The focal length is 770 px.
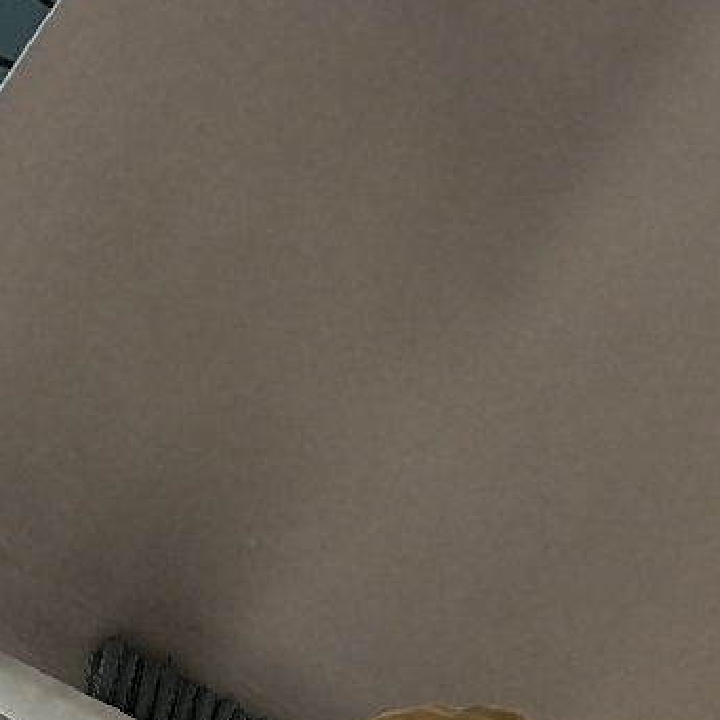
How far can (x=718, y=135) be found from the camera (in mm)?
222

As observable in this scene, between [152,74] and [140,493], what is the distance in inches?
5.76

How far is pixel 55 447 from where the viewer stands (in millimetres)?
269

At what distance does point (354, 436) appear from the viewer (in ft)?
0.846

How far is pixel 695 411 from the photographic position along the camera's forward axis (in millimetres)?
247

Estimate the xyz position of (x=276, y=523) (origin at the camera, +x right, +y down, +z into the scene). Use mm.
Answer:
(-30, 58, 269)

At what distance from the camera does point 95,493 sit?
0.893ft

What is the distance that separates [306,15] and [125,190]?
83 millimetres

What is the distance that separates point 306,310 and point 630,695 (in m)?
0.202

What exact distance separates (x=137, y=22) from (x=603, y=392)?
0.198 meters

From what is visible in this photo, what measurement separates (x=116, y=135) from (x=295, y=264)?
7.4 cm

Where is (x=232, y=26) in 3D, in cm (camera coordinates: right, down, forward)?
(-4.2, -10.5, 22.5)

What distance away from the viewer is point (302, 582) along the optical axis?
27.5 cm

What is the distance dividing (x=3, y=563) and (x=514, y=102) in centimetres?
26.3

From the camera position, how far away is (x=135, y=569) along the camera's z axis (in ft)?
0.917

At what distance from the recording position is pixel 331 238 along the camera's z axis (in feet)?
0.790

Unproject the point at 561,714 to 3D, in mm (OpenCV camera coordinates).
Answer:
(78, 148, 285)

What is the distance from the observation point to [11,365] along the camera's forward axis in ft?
0.860
